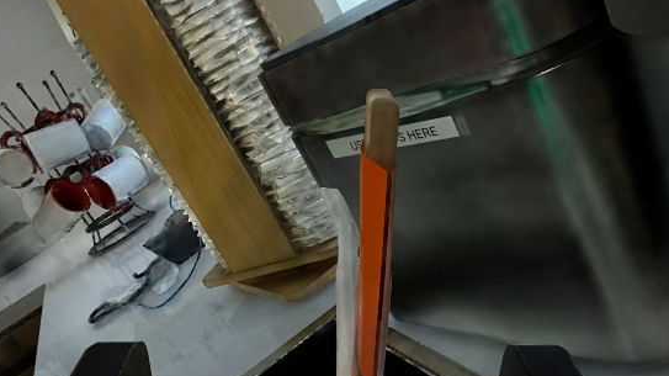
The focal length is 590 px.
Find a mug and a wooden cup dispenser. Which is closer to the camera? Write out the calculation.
Mug: pixel (52, 226), depth: about 128.7 cm
Wooden cup dispenser: pixel (248, 237), depth: about 61.4 cm
Comparison: 61.4 < 128.7
Closer to the camera: wooden cup dispenser
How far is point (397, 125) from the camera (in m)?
0.07
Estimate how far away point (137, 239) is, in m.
1.32
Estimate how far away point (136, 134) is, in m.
0.62
